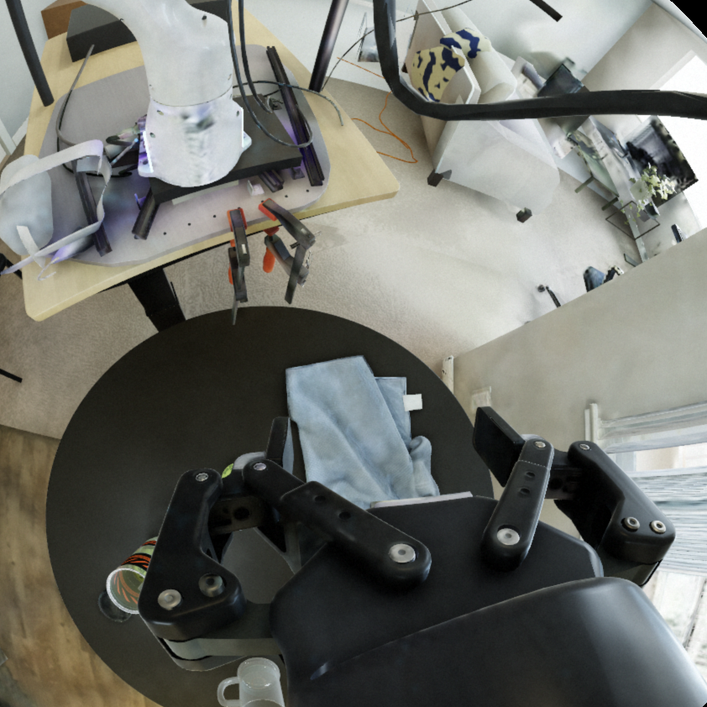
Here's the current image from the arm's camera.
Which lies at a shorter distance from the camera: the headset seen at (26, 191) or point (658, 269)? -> headset seen at (26, 191)
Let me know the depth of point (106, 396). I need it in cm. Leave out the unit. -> 58.0
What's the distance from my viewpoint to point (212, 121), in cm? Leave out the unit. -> 35.4
